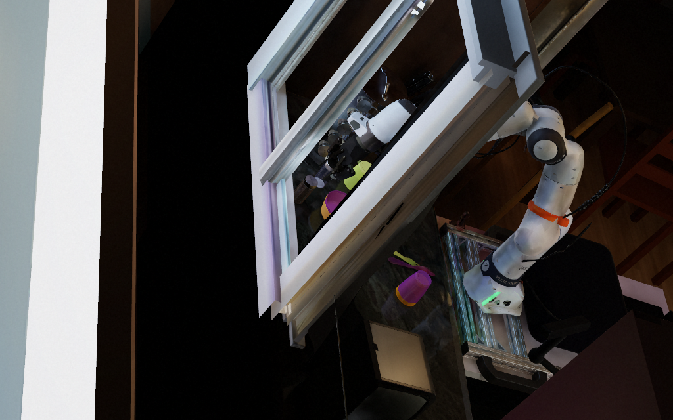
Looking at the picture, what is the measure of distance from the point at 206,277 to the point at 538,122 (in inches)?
45.68

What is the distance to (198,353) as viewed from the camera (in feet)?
14.450

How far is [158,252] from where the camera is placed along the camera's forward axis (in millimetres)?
4961

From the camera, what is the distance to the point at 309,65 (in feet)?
14.957

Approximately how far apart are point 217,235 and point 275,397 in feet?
2.674

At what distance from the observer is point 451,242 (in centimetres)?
463.7

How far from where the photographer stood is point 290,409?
3824mm

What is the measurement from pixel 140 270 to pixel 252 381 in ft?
3.870

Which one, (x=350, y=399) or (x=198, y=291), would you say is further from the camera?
(x=198, y=291)

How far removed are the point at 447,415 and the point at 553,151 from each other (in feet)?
2.671

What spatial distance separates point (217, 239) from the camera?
452.4 cm

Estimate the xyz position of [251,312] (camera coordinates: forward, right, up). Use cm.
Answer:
(414.9, -24.6, -29.7)

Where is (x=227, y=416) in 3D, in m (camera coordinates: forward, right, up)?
(4.089, -0.310, -0.589)

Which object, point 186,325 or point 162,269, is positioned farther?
point 162,269

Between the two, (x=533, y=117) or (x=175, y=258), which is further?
(x=175, y=258)

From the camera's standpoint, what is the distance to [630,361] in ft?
8.652

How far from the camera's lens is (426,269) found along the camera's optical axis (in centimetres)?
445.8
